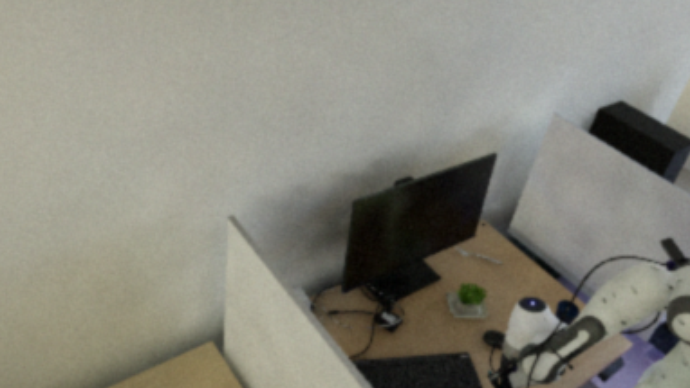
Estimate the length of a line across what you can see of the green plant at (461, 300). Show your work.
True size: about 13.3 cm
Edge pixels: (447, 300), (483, 300)
Size in the image = 483 - 447 = 36 px
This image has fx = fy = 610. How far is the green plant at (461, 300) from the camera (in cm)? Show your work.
Distance = focal length * true size / size in the image = 610 * 13.3 / 36 = 225.4 cm
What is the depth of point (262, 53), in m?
1.51
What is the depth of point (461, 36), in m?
1.96
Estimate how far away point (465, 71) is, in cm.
207.3
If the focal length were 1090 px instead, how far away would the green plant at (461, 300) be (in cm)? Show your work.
Distance = focal length * true size / size in the image = 1090 * 13.3 / 36 = 402.7 cm
